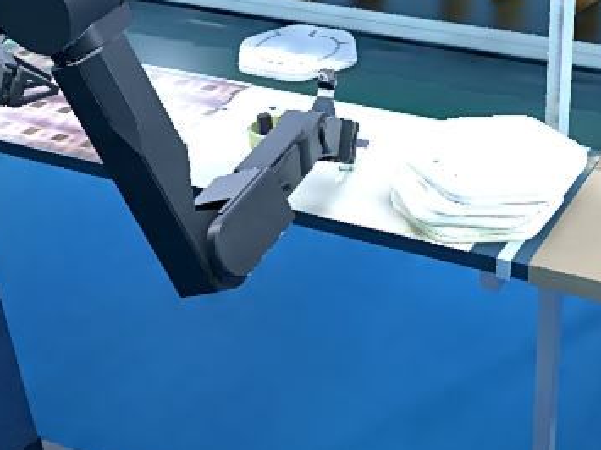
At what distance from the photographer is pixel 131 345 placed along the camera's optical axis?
2.79 metres

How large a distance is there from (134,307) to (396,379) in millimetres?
755

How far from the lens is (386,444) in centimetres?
241.4

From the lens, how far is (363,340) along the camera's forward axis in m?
2.73

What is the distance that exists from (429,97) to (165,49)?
616 millimetres

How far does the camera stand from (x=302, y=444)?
2.44 metres

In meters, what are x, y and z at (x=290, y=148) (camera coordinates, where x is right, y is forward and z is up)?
(-0.014, 1.532, 0.106)

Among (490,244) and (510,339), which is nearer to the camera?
(490,244)

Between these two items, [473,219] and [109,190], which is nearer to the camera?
[473,219]

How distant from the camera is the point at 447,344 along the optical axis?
269.0cm

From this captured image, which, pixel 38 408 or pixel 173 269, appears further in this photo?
pixel 38 408

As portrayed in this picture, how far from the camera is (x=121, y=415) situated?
8.428 feet

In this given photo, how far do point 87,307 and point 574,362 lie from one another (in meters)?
1.26

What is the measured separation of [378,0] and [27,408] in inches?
52.35

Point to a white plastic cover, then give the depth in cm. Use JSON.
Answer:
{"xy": [420, 188], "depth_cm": 163.2}

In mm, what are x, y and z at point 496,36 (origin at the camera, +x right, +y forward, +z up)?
(406, 2265, 390)

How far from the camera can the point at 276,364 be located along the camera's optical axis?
267.8 cm

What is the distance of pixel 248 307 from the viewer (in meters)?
2.89
